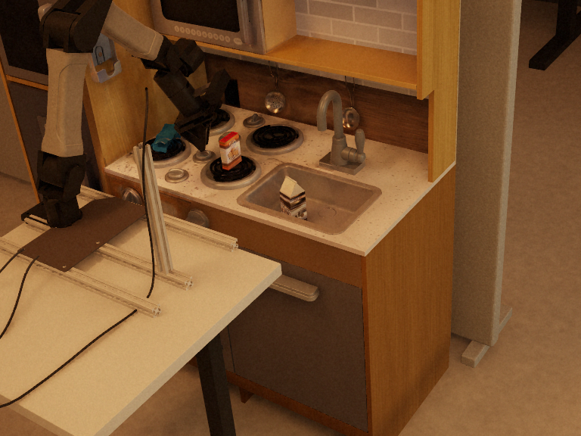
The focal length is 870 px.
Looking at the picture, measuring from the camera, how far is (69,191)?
1.634 meters

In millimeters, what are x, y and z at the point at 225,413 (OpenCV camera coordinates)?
(-117, 355, 1574)

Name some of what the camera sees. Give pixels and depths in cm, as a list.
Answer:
- slotted skimmer (278, 104): 208.2 cm
- tap spout (323, 110): 175.3 cm

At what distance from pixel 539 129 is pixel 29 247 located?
215.2 cm

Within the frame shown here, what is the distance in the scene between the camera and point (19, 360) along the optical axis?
139.4cm

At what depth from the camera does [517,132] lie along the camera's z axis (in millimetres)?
3202

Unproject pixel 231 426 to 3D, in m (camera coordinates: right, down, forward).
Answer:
(-0.110, 0.385, 1.602)

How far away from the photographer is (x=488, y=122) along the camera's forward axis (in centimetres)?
188.7

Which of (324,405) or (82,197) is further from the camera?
(324,405)

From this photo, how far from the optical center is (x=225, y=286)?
151.4cm

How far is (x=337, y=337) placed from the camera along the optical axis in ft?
5.921

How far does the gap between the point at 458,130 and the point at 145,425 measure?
1.030 metres

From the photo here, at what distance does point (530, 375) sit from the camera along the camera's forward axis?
2.166 metres

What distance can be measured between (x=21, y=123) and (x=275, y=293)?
768 millimetres

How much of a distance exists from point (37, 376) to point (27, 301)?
0.203 meters

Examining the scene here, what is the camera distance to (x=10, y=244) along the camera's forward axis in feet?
5.413

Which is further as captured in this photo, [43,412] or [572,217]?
[572,217]

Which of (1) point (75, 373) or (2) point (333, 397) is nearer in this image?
(1) point (75, 373)
